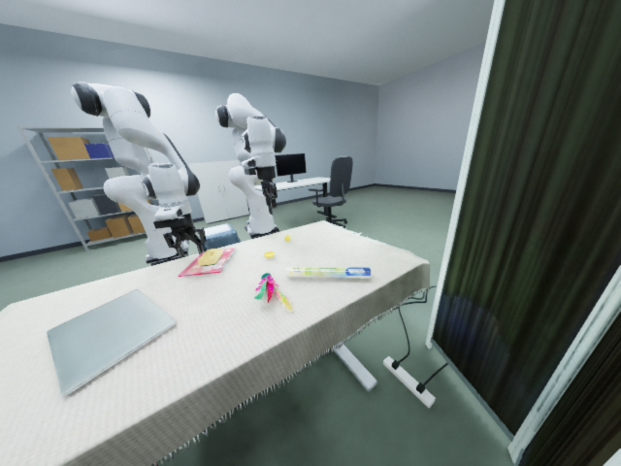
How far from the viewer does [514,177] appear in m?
0.64

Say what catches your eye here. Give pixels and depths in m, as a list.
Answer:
- yellow sponge (215,252): 0.871 m
- colourful feather shuttlecock (267,275): 0.690 m
- grey laptop (102,328): 0.531 m

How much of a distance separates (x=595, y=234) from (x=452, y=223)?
0.42m

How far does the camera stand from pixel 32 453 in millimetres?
311

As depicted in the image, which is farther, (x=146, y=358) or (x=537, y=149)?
(x=537, y=149)

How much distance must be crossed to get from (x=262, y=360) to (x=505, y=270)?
87.3cm

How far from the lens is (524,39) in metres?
0.57

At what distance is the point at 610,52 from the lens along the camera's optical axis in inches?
16.91

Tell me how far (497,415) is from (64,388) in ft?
4.64

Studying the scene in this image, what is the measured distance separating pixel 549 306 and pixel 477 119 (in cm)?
67.1

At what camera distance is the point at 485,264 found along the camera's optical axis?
770 millimetres

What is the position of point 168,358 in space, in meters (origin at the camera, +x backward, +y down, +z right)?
(-0.449, 0.293, -0.331)

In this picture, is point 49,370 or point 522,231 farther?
point 522,231

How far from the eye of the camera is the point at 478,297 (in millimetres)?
817

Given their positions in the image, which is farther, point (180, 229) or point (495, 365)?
point (495, 365)

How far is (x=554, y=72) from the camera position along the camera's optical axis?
517 mm

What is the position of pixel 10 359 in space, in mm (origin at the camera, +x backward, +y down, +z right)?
(-479, 315, -747)

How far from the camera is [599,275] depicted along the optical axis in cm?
48.4
